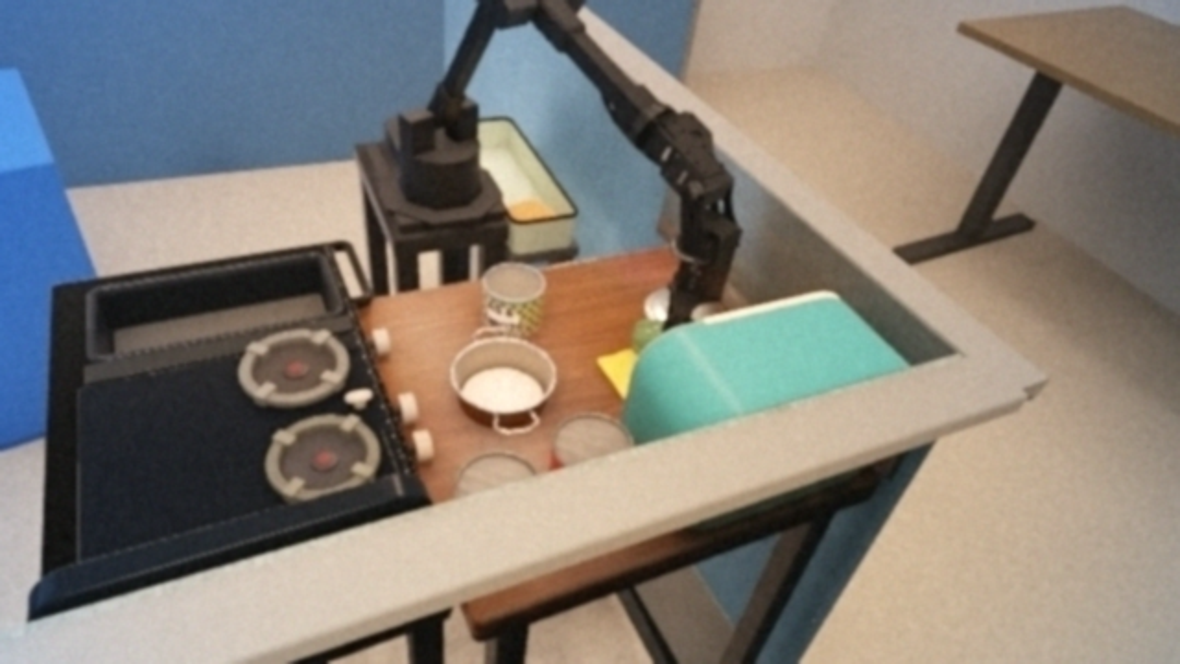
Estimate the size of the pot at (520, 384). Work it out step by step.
Actual size ≈ 10.1 cm
Edges: (454, 359), (547, 401)
Size in the image = √((547 − 454)² + (401 − 359)²) = 102 px
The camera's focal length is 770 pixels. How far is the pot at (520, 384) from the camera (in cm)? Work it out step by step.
Depth = focal length × actual size ÷ size in the image = 770 × 10.1 ÷ 102 = 76.2 cm
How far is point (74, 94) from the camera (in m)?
1.963
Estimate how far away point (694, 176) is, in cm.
65.9
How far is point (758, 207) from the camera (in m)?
0.807
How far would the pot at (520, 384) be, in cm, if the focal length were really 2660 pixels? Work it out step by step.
Depth = focal length × actual size ÷ size in the image = 2660 × 10.1 ÷ 102 = 263.4 cm
